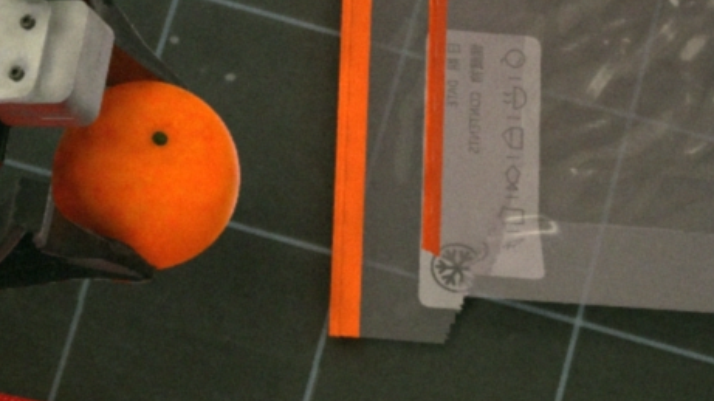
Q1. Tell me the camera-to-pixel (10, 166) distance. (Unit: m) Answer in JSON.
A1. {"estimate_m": 1.55}

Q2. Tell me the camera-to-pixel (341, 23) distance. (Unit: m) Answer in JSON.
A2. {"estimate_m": 1.59}

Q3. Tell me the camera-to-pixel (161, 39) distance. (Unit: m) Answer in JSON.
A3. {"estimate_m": 1.58}

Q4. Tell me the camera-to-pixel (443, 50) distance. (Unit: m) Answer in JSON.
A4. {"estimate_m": 1.45}

